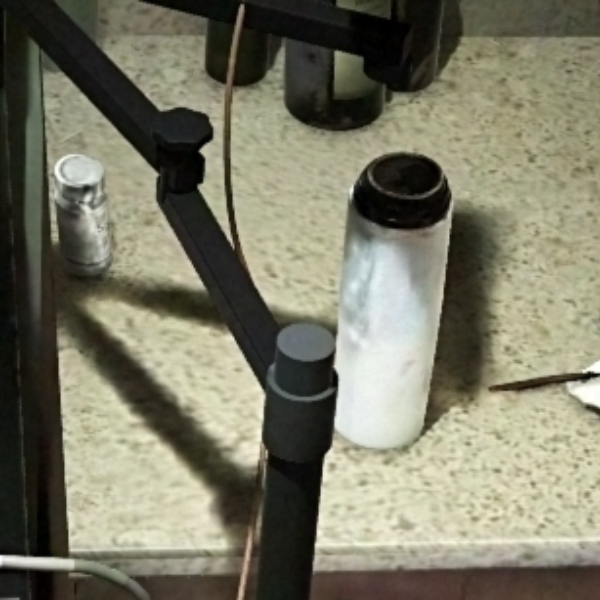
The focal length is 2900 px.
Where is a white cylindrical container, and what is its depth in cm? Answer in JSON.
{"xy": [407, 280], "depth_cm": 199.6}
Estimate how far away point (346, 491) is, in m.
2.066
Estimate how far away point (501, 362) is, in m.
2.190
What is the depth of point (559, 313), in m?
2.241
